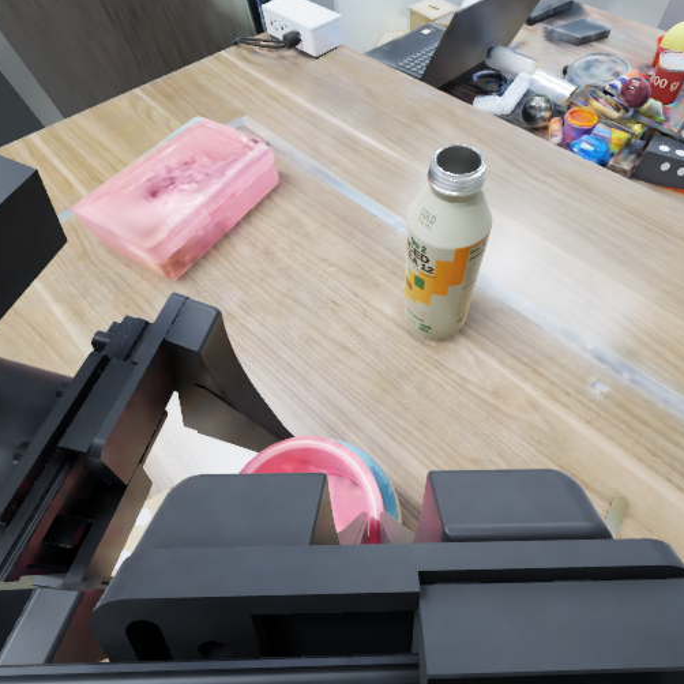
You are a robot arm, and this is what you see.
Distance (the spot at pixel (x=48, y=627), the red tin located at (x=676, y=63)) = 40.3 inches
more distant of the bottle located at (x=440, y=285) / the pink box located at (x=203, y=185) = the pink box
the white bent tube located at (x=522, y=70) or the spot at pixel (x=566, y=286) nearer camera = the spot at pixel (x=566, y=286)
